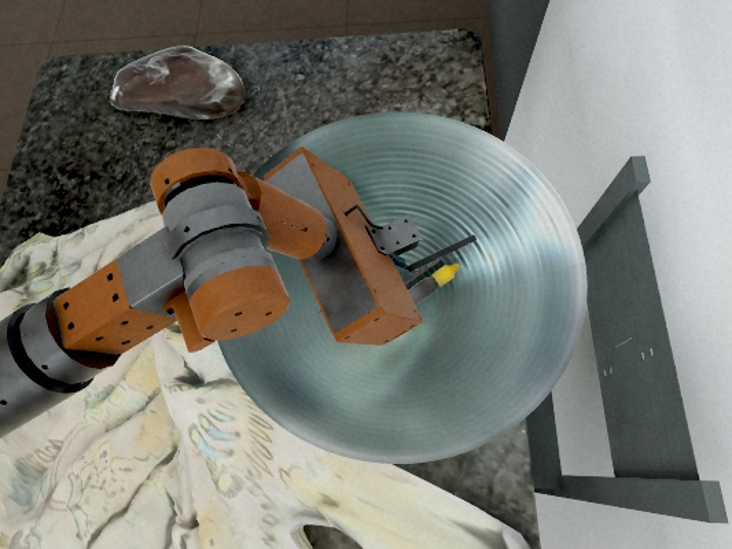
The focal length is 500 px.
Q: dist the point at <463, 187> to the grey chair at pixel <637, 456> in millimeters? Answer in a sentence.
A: The Euclidean distance from the point at <463, 187> to the grey chair at pixel <637, 456> measures 390 mm.
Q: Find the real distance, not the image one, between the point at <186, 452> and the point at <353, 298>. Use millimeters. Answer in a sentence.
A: distance from the point at <186, 452> to the point at <353, 298> is roughly 379 mm
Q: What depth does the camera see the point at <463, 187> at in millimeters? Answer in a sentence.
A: The photo places the point at <463, 187> at a depth of 606 mm.
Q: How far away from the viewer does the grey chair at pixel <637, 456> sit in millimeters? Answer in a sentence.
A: The distance from the camera to the grey chair at pixel <637, 456> comes out to 622 mm.
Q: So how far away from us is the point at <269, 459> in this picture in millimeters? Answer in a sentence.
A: Seen from the camera, the point at <269, 459> lies at a depth of 570 mm.
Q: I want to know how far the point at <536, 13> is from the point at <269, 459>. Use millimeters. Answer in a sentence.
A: In the real scene, the point at <536, 13> and the point at <269, 459> are separated by 1226 mm, point to point.
